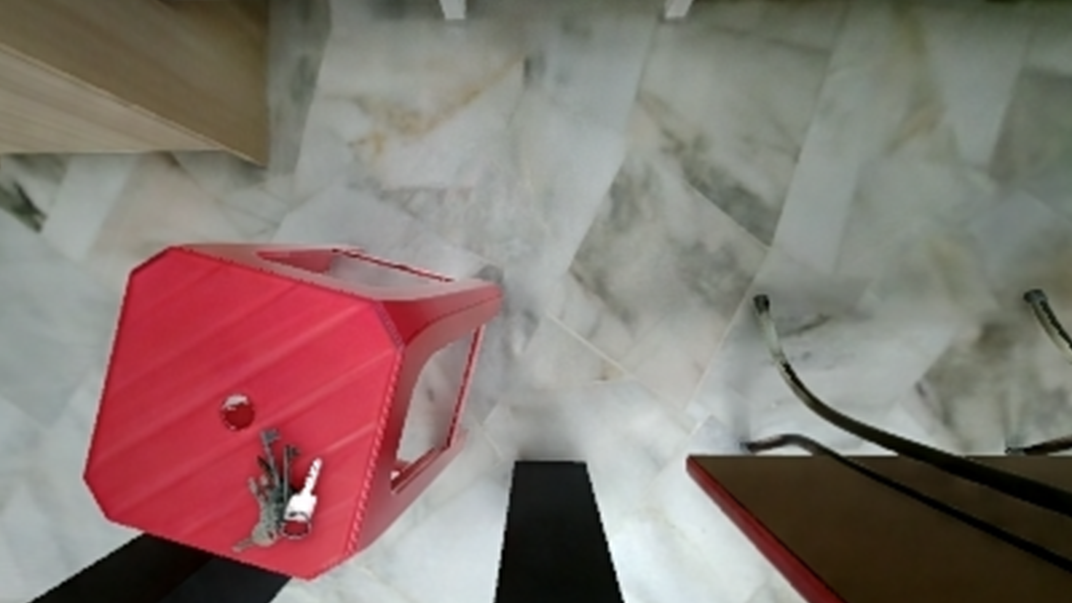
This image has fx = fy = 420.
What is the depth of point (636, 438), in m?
0.816
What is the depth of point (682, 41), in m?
0.795
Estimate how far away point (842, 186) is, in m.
0.785
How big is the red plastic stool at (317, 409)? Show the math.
Actual size ≈ 46.3 cm
Endpoints: (110, 357), (463, 447)
Apparent size = sqrt((463 - 110)^2 + (447 - 357)^2) = 364 px
